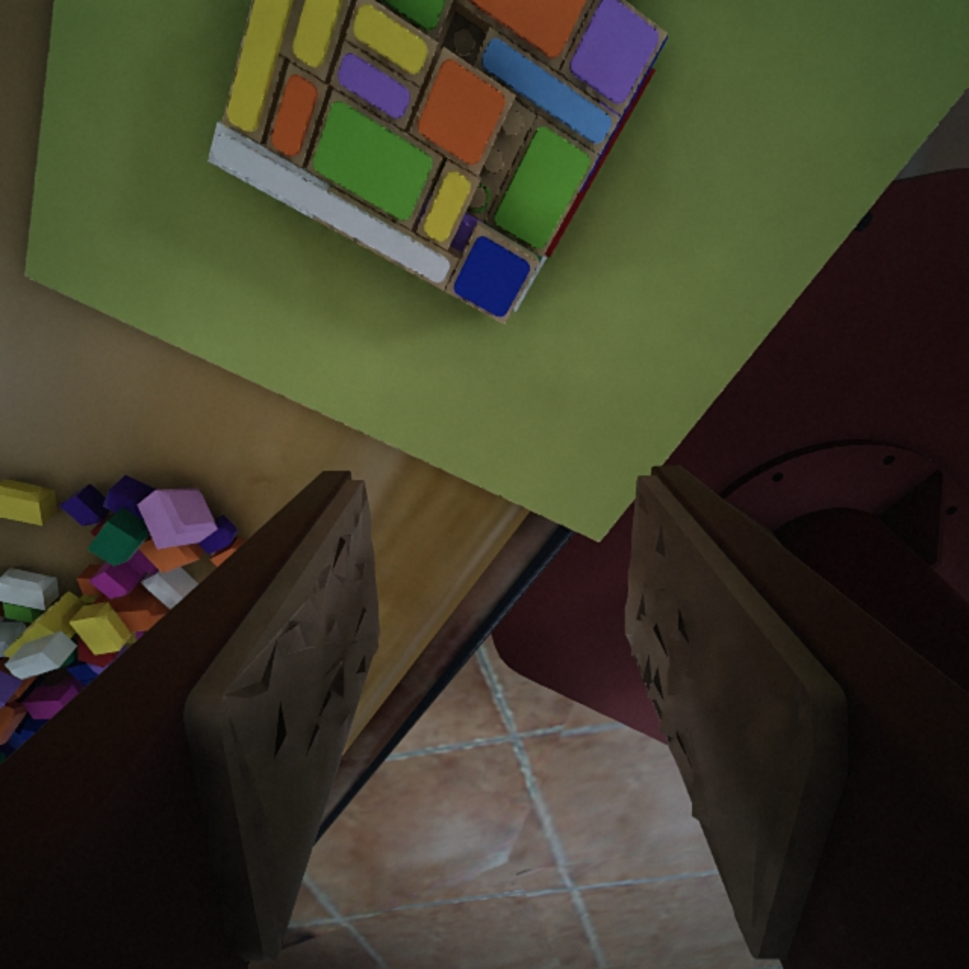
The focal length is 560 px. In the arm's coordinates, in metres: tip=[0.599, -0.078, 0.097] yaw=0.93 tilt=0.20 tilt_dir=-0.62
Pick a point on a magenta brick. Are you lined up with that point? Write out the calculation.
Magenta brick: pixel (118, 583)
Where the gripper would land: (493, 330)
Error right in the image ≈ -0.130 m
Error up in the image ≈ -0.082 m
Image right, in the arm's axes = (cos(yaw), sin(yaw)) = (cos(0.93), sin(0.93)) = (0.598, 0.802)
Image up, in the arm's axes = (-sin(yaw), cos(yaw)) = (-0.802, 0.598)
Move = error right * image right + error up * image up = -0.130 * (0.598, 0.802) + (-0.082) * (-0.802, 0.598) = (-0.012, -0.153) m
Goal = tip + move = (0.599, -0.078) + (-0.012, -0.153) = (0.587, -0.231) m
Length of the move = sqrt((-0.012)^2 + (-0.153)^2) = 0.153 m
Lined up (within 0.02 m)? 0.153 >= 0.02, so no
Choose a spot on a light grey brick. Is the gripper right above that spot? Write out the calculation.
Light grey brick: pixel (56, 645)
Where the gripper would land: (493, 330)
Error right in the image ≈ -0.150 m
Error up in the image ≈ -0.098 m
Image right, in the arm's axes = (cos(yaw), sin(yaw)) = (cos(0.93), sin(0.93)) = (0.598, 0.802)
Image up, in the arm's axes = (-sin(yaw), cos(yaw)) = (-0.802, 0.598)
Move = error right * image right + error up * image up = -0.150 * (0.598, 0.802) + (-0.098) * (-0.802, 0.598) = (-0.011, -0.179) m
Goal = tip + move = (0.599, -0.078) + (-0.011, -0.179) = (0.588, -0.257) m
Length of the move = sqrt((-0.011)^2 + (-0.179)^2) = 0.179 m
Lined up (within 0.02 m)? 0.179 >= 0.02, so no
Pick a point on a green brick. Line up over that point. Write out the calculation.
Green brick: pixel (121, 539)
Where the gripper would land: (493, 330)
Error right in the image ≈ -0.119 m
Error up in the image ≈ -0.060 m
Image right, in the arm's axes = (cos(yaw), sin(yaw)) = (cos(0.93), sin(0.93)) = (0.598, 0.802)
Image up, in the arm's axes = (-sin(yaw), cos(yaw)) = (-0.802, 0.598)
Move = error right * image right + error up * image up = -0.119 * (0.598, 0.802) + (-0.060) * (-0.802, 0.598) = (-0.023, -0.131) m
Goal = tip + move = (0.599, -0.078) + (-0.023, -0.131) = (0.576, -0.209) m
Length of the move = sqrt((-0.023)^2 + (-0.131)^2) = 0.133 m
Already lined up (within 0.02 m)? 0.133 >= 0.02, so no
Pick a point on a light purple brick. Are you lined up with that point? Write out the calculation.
Light purple brick: pixel (180, 520)
Where the gripper would land: (493, 330)
Error right in the image ≈ -0.099 m
Error up in the image ≈ -0.054 m
Image right, in the arm's axes = (cos(yaw), sin(yaw)) = (cos(0.93), sin(0.93)) = (0.598, 0.802)
Image up, in the arm's axes = (-sin(yaw), cos(yaw)) = (-0.802, 0.598)
Move = error right * image right + error up * image up = -0.099 * (0.598, 0.802) + (-0.054) * (-0.802, 0.598) = (-0.016, -0.112) m
Goal = tip + move = (0.599, -0.078) + (-0.016, -0.112) = (0.583, -0.190) m
Length of the move = sqrt((-0.016)^2 + (-0.112)^2) = 0.113 m
Lined up (within 0.02 m)? 0.113 >= 0.02, so no
